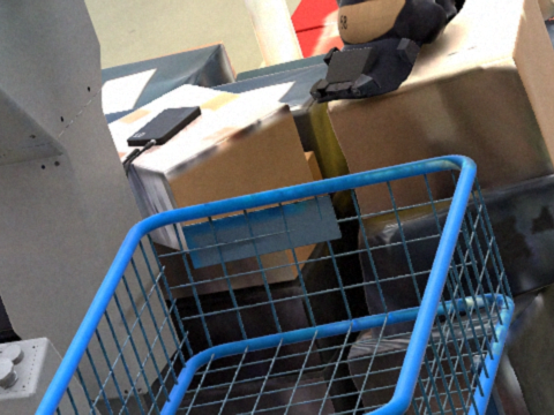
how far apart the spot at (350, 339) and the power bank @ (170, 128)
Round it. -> roughly 0.5 m
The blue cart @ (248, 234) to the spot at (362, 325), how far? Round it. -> roughly 0.2 m
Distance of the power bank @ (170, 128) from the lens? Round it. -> roughly 4.4 m
